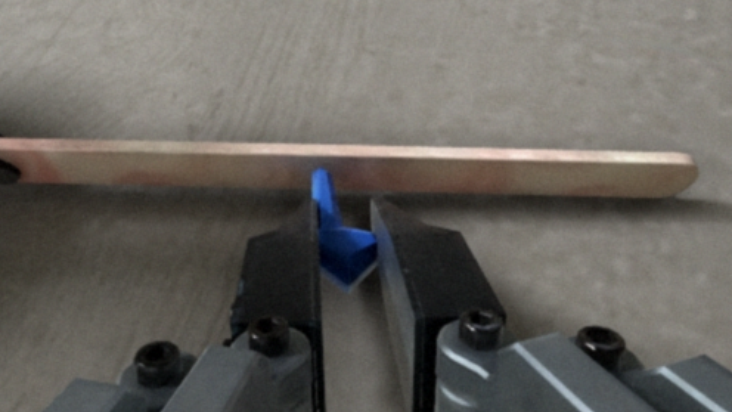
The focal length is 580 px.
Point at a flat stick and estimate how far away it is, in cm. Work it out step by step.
Pixel: (121, 154)
Endpoints: (0, 159), (697, 176)
Span in the image = √((697 - 0)² + (176 - 159)²) = 697 px
Actual span ≈ 17.0 cm
Depth = focal length × actual span / span in the image = 580 × 17.0 / 697 = 14.1 cm
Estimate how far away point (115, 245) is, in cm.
14.7
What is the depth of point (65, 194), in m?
0.157
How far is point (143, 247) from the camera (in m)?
0.147
